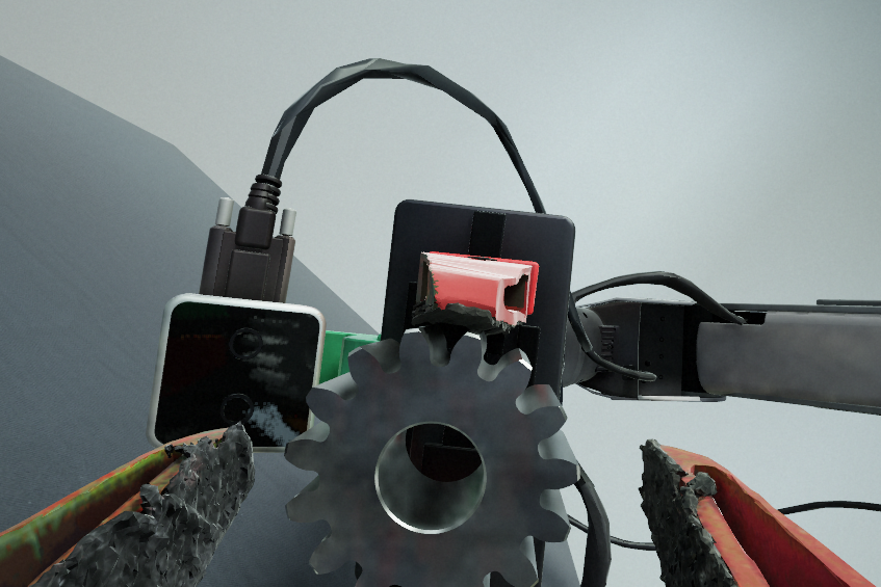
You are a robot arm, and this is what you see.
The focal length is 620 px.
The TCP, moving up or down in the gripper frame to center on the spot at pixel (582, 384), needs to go 13.4 centimetres down.
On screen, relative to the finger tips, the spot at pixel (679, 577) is lower.
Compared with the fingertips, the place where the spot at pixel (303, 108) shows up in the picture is higher.
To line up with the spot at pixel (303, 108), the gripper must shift left.
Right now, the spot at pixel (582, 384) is 41.4 centimetres from the gripper tips.
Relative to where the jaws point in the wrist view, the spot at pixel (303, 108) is 6.3 centimetres up.
